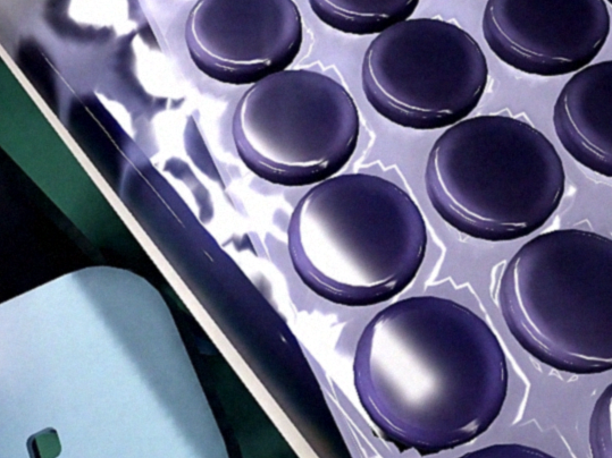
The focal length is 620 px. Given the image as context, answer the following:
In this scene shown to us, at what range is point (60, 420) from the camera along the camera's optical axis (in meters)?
0.54

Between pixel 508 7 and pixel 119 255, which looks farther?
pixel 119 255

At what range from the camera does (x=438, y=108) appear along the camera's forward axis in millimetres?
227

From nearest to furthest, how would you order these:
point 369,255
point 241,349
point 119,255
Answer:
point 369,255 < point 241,349 < point 119,255

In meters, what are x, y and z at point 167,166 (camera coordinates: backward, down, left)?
(-0.239, -0.024, 0.054)

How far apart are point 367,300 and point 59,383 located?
1.452 feet

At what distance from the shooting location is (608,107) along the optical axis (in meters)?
0.22

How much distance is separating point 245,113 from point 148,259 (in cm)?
89.2

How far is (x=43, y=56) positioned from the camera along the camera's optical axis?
0.877ft

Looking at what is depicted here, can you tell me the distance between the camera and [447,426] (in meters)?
0.18

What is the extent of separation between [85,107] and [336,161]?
11.1cm

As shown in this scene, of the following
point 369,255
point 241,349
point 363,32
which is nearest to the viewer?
point 369,255

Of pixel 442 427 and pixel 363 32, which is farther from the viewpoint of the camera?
pixel 363 32

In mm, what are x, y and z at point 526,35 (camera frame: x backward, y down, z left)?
(-238, -74, -84)

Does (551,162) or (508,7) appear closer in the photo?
(551,162)

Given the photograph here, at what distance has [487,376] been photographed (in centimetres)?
18.8

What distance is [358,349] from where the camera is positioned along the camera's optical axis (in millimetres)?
194

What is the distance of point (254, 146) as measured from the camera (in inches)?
8.77

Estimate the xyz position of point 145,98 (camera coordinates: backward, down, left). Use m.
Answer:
(-0.253, -0.054, 0.066)

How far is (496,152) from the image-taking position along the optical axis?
218 millimetres

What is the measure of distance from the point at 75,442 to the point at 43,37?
38.6 centimetres

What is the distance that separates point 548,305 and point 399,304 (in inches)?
1.85

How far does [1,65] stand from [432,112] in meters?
1.27
